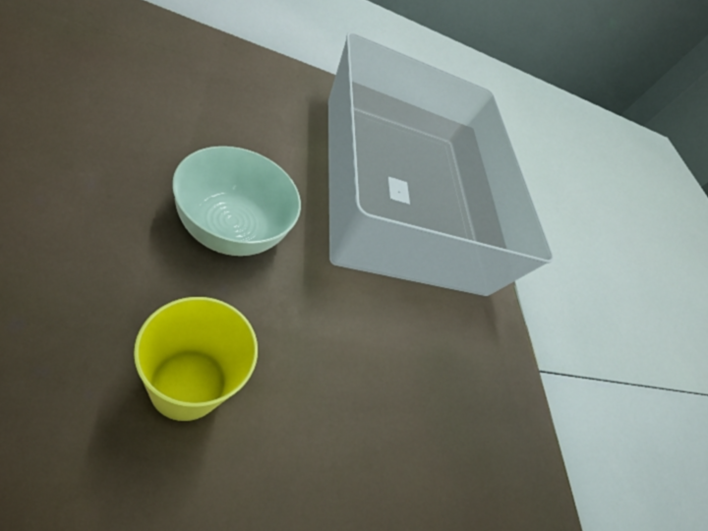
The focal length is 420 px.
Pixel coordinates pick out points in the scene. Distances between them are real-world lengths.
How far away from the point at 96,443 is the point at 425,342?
1.019 ft

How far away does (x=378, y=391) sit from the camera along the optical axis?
410 millimetres

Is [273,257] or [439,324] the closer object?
[273,257]

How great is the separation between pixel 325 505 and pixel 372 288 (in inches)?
8.69

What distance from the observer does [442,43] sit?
926mm

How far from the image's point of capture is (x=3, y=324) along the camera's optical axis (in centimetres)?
31.8

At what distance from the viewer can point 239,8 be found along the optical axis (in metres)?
0.679

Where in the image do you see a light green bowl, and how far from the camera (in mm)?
[215,188], 452 mm

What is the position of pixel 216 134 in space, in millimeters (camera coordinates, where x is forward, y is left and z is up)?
(509, 164, 156)

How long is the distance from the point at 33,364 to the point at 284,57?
534 mm

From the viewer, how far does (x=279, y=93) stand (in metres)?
0.600

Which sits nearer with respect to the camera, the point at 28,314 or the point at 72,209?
the point at 28,314

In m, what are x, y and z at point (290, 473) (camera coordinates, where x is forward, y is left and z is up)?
(0.340, 0.051, -0.167)

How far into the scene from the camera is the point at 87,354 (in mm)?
329

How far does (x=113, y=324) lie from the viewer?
0.348 m

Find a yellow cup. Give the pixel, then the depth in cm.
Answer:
(212, 342), 34.5 cm

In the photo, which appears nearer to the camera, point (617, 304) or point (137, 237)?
point (137, 237)

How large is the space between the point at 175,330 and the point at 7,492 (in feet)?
0.448

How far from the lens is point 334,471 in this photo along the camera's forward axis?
35.5 centimetres

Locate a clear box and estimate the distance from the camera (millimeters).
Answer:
[434, 208], 594 millimeters
